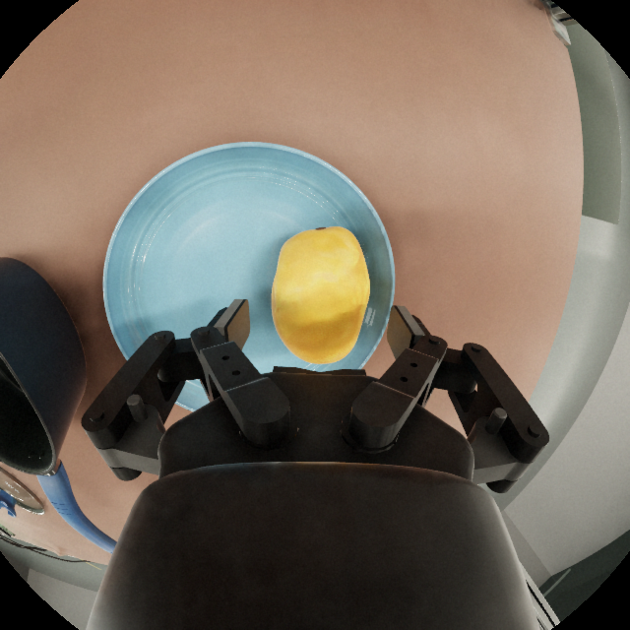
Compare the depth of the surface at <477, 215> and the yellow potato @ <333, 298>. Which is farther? surface at <477, 215>
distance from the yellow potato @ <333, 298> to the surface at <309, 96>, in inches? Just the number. 5.5
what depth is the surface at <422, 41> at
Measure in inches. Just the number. 5.2
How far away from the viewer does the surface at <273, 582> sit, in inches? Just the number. 0.6
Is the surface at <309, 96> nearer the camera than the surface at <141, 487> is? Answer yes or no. Yes.
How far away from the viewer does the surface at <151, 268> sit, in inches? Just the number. 6.3
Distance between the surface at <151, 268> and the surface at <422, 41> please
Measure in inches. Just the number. 11.2
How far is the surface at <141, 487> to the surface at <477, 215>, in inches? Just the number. 19.7
